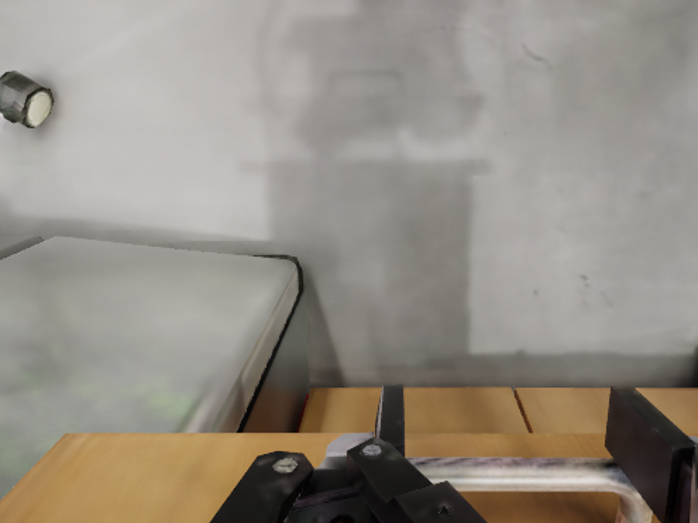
Sideways and up-down adjustment to point the claw at pixel (82, 482)? Use cm.
=> I'd say 15.2 cm left and 4.2 cm down.
depth from camera for pixel (127, 395)
Use cm.
=> Maybe 45.7 cm.
Compute the lateral displacement of pixel (127, 395) from the center of the fingertips. Use cm.
=> 26.9 cm left.
Does pixel (192, 416) lie on the left-hand or right-hand side of the gripper?
=> I'm going with left.
Along the direction of approach, how far does pixel (192, 416) lie ahead of the tips? Use cm.
=> About 24.2 cm along the axis.
